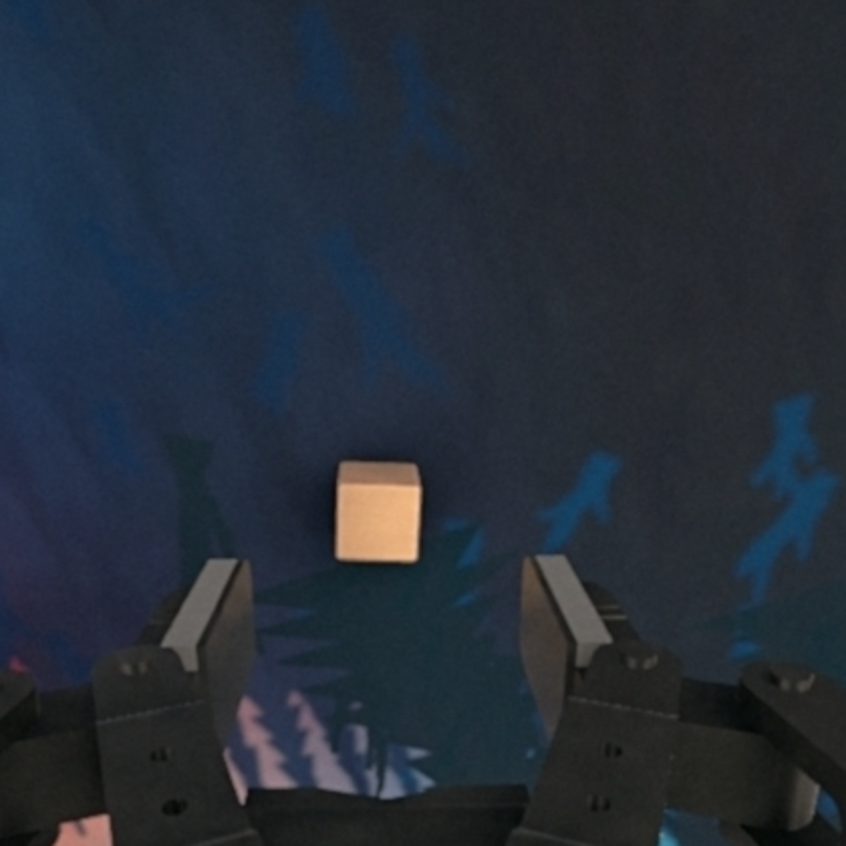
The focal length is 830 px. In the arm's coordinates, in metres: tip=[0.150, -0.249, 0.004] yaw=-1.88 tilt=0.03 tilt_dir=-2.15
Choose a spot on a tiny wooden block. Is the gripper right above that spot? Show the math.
Tiny wooden block: pixel (393, 508)
Where the gripper would land: (382, 522)
Offset right in the image ≈ 0.003 m
Offset up in the image ≈ 0.004 m
Image right, in the arm's axes = (cos(yaw), sin(yaw)) = (cos(-1.88), sin(-1.88)) = (-0.304, -0.953)
Image up, in the arm's axes = (-sin(yaw), cos(yaw)) = (0.953, -0.304)
Move = offset right · image right + offset up · image up = 0.003 · (-0.304, -0.953) + 0.004 · (0.953, -0.304) = (0.003, -0.004) m
Goal = tip + move = (0.150, -0.249) + (0.003, -0.004) = (0.153, -0.253) m
Length of the move = √(0.003² + (-0.004)²) = 0.005 m
Lined up (within 0.02 m)? 0.005 < 0.02, so yes
